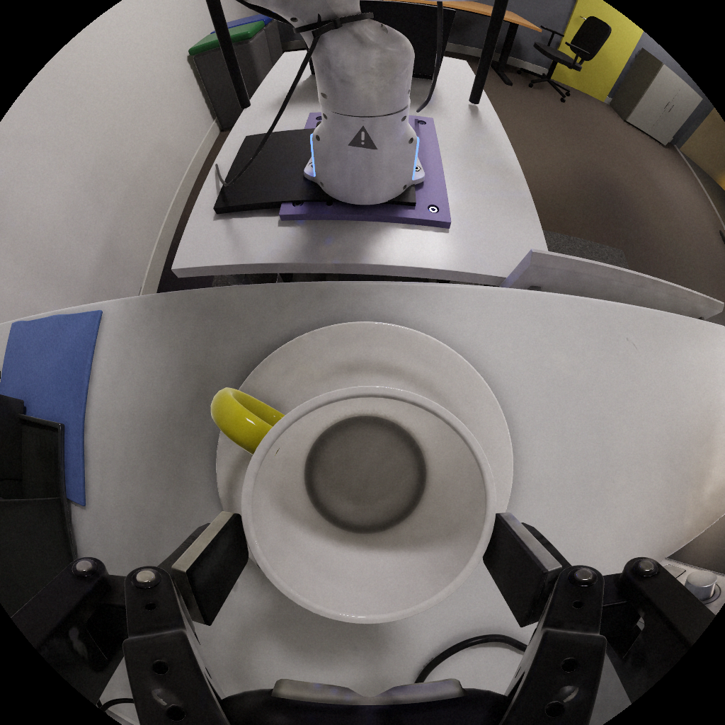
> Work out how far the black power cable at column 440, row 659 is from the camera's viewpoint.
139mm or so.
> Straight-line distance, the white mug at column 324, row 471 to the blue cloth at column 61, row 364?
It's about 296mm.
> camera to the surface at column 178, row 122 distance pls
That's 1065mm.
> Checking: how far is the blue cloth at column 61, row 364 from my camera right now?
Around 198mm.
